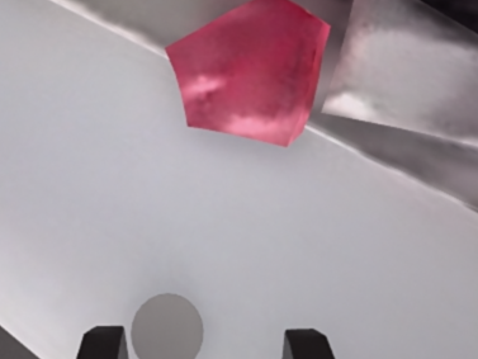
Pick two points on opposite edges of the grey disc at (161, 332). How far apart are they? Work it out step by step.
True span ≈ 2.3 cm
Endpoints: (130, 332), (202, 332)
Apparent span = 202 − 130 = 72 px
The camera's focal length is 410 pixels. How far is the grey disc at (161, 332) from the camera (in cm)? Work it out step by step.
Depth = focal length × true span / apparent span = 410 × 2.3 / 72 = 13.1 cm
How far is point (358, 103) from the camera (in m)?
0.152
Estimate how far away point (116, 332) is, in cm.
8.6
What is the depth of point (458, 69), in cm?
16.0
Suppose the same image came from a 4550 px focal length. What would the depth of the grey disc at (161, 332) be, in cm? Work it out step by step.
Depth = focal length × true span / apparent span = 4550 × 2.3 / 72 = 145.3 cm
